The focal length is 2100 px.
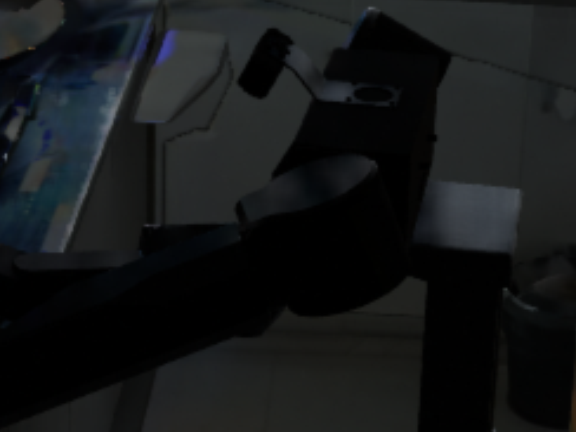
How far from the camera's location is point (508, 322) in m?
3.922

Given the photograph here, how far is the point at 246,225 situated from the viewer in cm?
184.9

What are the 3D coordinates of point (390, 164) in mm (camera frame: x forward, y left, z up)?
(1935, -95, 48)

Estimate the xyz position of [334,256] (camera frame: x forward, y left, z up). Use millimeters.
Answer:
(1840, -40, -35)

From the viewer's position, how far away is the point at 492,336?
206.4 centimetres

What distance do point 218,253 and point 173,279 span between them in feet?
0.149

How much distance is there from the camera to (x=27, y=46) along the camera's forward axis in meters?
3.399

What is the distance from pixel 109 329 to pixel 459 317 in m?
0.388

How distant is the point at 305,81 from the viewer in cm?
203.1

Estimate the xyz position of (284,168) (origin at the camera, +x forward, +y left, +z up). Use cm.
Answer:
(234.8, 0.4, 5.3)

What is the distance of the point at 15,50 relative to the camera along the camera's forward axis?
339.4 cm

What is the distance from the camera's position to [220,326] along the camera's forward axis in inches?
73.28

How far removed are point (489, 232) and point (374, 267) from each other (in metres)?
0.233

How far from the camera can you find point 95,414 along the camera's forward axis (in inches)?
140.00

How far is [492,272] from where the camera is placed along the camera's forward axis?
202.2 centimetres

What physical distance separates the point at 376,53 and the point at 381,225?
0.352m

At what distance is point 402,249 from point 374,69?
294 millimetres
